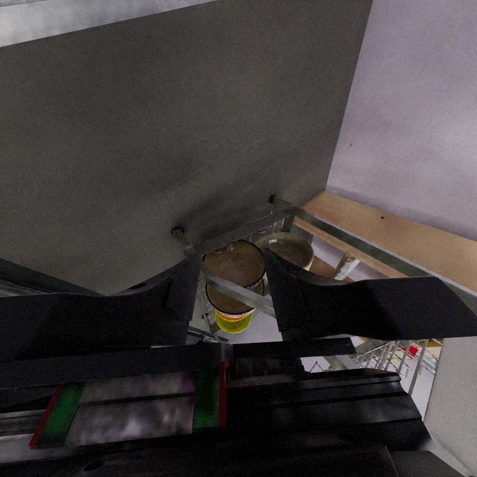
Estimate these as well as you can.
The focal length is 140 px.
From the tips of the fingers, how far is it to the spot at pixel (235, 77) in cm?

Approximately 24.8 cm.

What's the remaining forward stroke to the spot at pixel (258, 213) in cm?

Approximately 21.1 cm.

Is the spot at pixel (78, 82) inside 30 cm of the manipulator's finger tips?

Yes.

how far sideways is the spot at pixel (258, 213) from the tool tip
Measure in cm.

Right: 8.0 cm.

